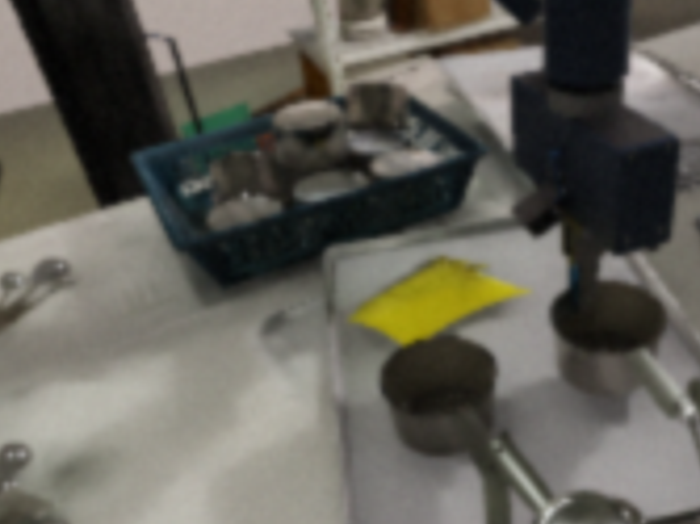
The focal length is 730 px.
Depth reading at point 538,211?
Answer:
50.6 cm
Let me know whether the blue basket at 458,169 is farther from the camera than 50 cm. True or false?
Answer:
true
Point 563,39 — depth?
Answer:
44.2 cm
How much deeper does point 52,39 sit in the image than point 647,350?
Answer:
63.3 cm
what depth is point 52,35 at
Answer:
113.5 cm
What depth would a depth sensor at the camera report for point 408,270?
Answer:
75.6 cm
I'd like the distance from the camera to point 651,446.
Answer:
50.6 cm
